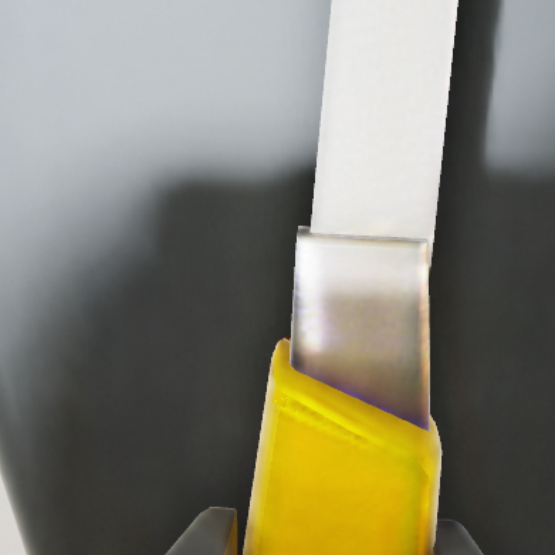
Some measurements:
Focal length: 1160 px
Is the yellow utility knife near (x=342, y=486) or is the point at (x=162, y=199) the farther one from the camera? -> The point at (x=162, y=199).
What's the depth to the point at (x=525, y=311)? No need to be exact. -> 13 centimeters.
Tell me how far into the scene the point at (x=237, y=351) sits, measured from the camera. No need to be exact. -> 13 centimeters.
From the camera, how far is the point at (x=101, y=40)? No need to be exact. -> 12 centimeters.
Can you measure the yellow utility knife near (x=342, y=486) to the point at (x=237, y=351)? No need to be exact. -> 3 centimeters.
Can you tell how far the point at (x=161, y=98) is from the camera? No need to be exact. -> 12 centimeters.
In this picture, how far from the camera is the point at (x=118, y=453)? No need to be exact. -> 14 centimeters.
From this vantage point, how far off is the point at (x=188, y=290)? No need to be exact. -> 13 centimeters.
